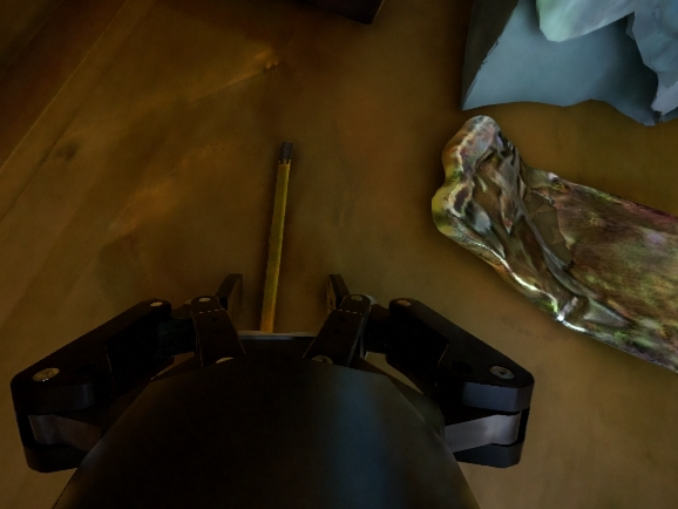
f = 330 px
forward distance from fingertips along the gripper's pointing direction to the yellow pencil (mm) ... 10
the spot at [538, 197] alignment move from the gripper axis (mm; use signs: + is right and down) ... 160, -49
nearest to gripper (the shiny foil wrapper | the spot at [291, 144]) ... spot at [291, 144]
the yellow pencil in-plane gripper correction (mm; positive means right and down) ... -6, -24
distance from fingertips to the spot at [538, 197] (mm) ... 170
